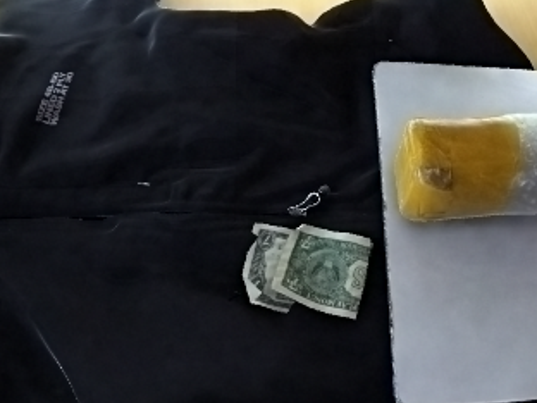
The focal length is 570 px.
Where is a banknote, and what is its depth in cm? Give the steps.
Position in the image: (326, 271)
Edges: (246, 258), (364, 282)
Apparent size = sqrt((364 - 246)^2 + (282 - 258)^2) = 120 px
True size: about 8.9 cm
Depth = focal length * true size / apparent size = 570 * 8.9 / 120 = 42.3 cm
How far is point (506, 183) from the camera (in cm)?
37.7
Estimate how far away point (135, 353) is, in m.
0.362
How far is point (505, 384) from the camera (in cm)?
34.9
